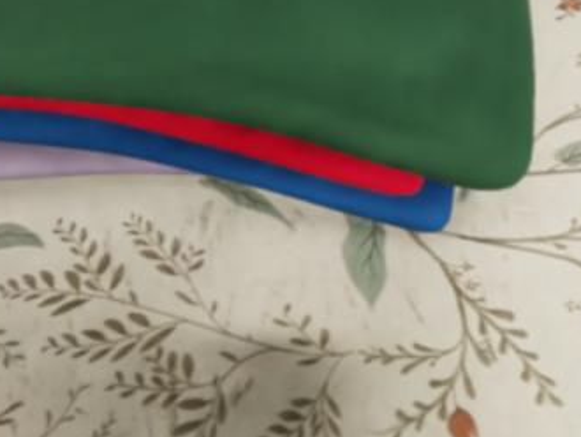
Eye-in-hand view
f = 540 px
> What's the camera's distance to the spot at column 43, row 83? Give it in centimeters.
15.9 cm.
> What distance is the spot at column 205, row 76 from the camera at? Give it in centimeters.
Maybe 15.4 cm.
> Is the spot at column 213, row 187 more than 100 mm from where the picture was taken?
Yes
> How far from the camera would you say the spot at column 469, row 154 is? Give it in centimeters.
It's roughly 15.5 cm from the lens.
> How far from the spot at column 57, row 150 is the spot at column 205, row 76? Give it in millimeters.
The distance is about 76 mm.
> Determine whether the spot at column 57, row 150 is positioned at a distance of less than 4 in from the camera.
No
